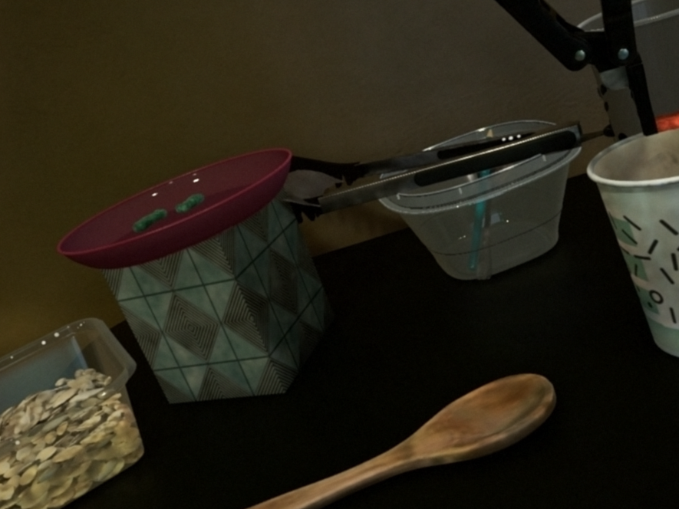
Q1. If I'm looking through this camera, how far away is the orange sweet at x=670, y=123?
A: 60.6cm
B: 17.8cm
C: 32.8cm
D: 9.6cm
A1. C: 32.8cm

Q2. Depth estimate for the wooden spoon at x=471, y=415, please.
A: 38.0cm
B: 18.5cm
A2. A: 38.0cm

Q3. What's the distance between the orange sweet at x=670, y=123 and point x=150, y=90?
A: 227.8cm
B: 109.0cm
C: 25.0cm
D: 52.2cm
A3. D: 52.2cm

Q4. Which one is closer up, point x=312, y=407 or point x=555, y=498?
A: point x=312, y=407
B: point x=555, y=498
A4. B: point x=555, y=498

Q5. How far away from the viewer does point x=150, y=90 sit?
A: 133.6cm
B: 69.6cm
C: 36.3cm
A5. B: 69.6cm

